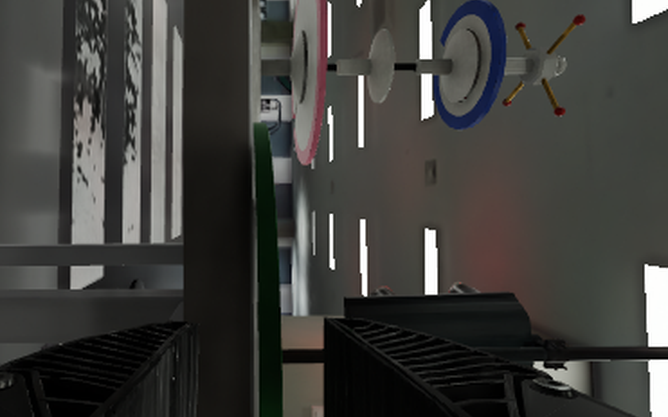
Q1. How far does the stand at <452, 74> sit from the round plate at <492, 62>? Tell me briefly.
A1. Around 5.3 centimetres, point to point.

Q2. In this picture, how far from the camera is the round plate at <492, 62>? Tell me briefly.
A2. It's 44.0 centimetres away.

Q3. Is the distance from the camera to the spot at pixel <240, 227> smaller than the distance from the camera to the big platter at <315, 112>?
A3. yes

